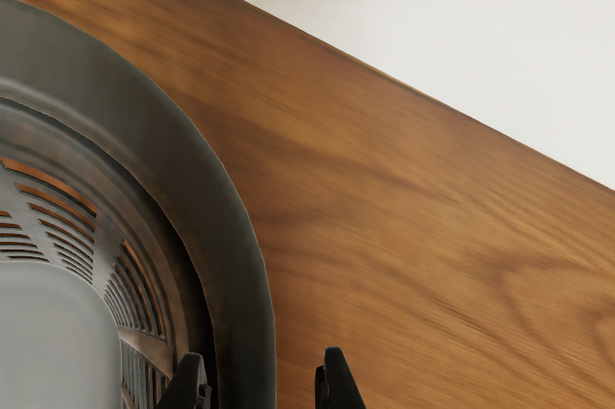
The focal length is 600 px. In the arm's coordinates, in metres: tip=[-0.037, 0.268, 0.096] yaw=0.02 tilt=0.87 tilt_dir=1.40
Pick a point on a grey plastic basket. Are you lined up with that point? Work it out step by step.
Grey plastic basket: pixel (58, 113)
Where the gripper would land if it went straight down: (259, 378)
Error right in the image ≈ -0.038 m
Error up in the image ≈ 0.049 m
Image right, in the arm's axes = (cos(yaw), sin(yaw)) = (cos(0.02), sin(0.02)) = (1.000, 0.020)
Image up, in the arm's axes = (-sin(yaw), cos(yaw)) = (-0.020, 1.000)
Move = error right × image right + error up × image up = -0.038 × (1.000, 0.020) + 0.049 × (-0.020, 1.000) = (-0.039, 0.048) m
Goal = tip + move = (-0.037, 0.268) + (-0.039, 0.048) = (-0.076, 0.316) m
Distance to move = √((-0.039)² + 0.048²) = 0.062 m
Lined up (within 0.02 m)? 0.062 ≥ 0.02, so no
